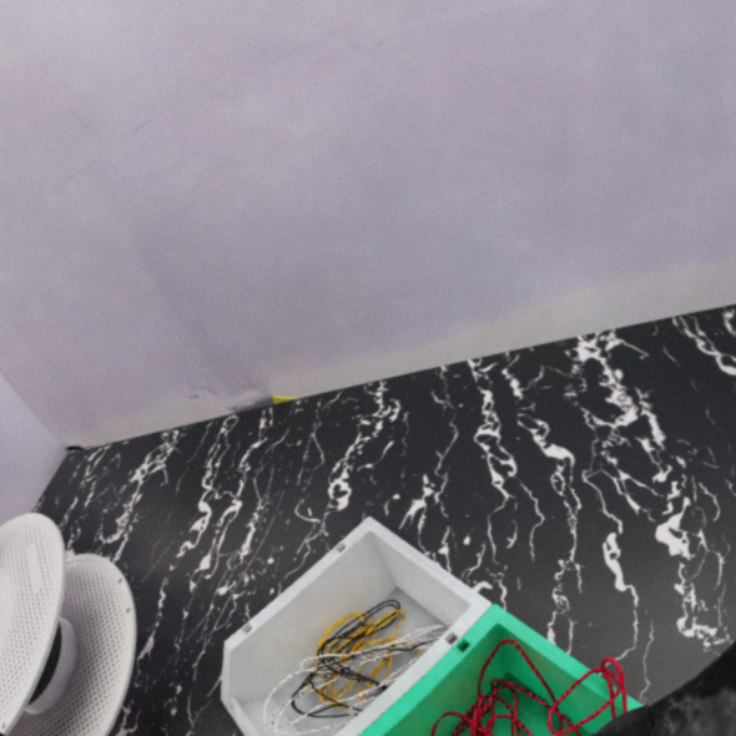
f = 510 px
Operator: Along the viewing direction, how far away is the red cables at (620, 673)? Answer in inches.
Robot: About 7.5 in.
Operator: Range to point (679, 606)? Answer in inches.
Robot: About 11.5 in.
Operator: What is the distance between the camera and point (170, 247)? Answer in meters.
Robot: About 0.567 m.
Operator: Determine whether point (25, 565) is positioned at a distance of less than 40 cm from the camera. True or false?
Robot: True.
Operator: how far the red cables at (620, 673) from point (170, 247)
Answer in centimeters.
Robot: About 59.6 cm.
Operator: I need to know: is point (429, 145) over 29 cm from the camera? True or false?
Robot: True.
